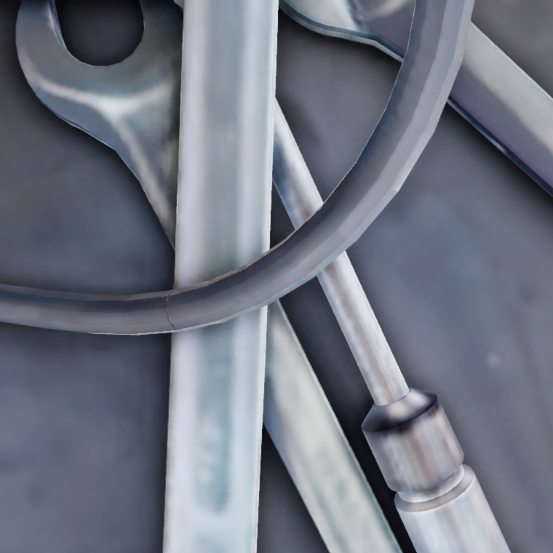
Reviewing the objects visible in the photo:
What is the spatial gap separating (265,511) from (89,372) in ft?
0.146

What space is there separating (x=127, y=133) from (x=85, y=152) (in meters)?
0.012

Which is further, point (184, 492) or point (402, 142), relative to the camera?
point (184, 492)

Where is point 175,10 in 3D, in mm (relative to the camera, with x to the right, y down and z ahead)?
(-19, -50, 111)

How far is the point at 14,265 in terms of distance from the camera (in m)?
0.116

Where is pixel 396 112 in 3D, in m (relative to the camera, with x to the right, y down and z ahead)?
(0.015, -0.020, 0.071)

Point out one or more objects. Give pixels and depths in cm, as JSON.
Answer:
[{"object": "dark grey cable", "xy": [259, 284], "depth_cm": 8.5}, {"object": "grey socket wrench", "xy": [405, 439], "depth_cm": 10.1}]

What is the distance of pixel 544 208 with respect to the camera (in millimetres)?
118

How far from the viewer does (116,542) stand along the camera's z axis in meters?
0.116

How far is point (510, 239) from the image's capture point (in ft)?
0.387

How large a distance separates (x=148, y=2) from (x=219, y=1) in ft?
0.062

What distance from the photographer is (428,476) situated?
10.1 cm

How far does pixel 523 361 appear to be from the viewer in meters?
0.118

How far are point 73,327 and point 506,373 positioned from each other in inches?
3.32

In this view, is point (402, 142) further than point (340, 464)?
No

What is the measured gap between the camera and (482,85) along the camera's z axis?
112 millimetres

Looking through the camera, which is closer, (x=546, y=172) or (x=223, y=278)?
(x=223, y=278)

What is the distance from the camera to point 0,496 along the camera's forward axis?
116 mm
